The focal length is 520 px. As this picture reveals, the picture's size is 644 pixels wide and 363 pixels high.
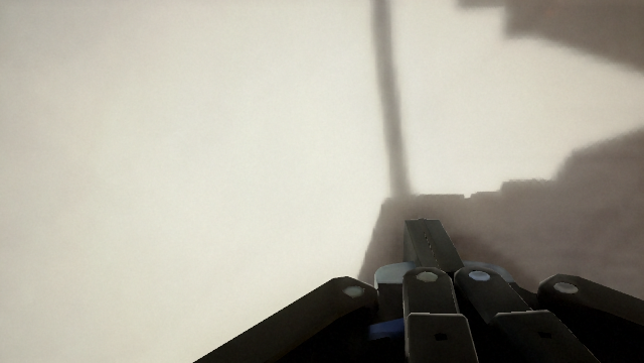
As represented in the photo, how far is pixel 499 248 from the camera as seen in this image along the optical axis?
6.97 inches

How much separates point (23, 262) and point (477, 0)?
0.693 ft

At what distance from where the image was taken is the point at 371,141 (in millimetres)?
199

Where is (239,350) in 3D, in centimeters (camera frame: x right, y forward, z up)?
(-1.6, 9.9, -3.2)

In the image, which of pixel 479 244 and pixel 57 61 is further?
pixel 57 61

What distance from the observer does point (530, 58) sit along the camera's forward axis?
216 millimetres

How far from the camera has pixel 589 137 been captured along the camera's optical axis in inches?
7.75

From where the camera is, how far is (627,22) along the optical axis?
0.733ft

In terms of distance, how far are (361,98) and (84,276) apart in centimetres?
12.2

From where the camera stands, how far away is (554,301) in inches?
4.54

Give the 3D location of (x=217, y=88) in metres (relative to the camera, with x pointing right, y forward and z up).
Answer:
(-0.043, 0.213, 0.038)

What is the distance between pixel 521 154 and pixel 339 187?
70 millimetres

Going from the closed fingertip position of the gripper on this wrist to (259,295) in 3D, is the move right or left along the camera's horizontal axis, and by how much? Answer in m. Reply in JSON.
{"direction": "left", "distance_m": 0.053}

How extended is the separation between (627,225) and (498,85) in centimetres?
7.1

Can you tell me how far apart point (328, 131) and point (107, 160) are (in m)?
0.086

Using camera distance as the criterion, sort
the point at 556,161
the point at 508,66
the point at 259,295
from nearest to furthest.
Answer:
the point at 259,295
the point at 556,161
the point at 508,66

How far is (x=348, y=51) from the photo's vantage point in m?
0.220

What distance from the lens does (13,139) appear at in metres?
0.204

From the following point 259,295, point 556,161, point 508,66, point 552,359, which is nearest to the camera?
point 552,359

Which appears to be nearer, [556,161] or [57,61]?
[556,161]

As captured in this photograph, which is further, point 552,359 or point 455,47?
point 455,47

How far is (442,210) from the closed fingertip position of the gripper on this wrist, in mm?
21

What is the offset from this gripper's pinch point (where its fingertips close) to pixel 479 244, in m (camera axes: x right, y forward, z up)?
(0.022, 0.007, 0.000)

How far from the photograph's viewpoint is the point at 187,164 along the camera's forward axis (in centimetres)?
19.6

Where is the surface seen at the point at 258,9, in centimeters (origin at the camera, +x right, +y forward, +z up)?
(-2.9, 23.3, 7.7)

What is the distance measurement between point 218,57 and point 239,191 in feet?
0.214

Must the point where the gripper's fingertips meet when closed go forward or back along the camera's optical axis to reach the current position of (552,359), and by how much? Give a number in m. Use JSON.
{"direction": "back", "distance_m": 0.083}
